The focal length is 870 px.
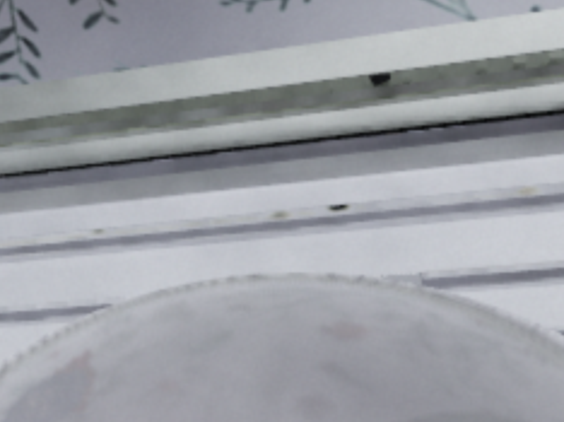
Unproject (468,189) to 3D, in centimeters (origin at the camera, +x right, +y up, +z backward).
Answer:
(5.1, 0.6, -23.7)

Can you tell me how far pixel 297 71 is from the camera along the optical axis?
23.5 cm

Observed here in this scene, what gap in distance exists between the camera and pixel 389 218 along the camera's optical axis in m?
0.254

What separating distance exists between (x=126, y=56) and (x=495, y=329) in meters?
0.154

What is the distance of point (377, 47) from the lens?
228mm

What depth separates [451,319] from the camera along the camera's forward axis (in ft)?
0.249

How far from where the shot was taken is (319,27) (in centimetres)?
20.3

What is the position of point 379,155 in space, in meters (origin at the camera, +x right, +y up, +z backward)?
(0.027, 0.015, -0.241)

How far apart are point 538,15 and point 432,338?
0.550 feet

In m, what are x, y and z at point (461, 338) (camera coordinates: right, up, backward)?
(0.015, -0.011, -0.072)

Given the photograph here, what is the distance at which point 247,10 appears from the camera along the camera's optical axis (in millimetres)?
201

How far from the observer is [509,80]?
0.239 metres

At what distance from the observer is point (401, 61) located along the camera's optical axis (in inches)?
9.08

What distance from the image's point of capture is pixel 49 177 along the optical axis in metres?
0.274

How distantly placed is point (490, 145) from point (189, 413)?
187 mm
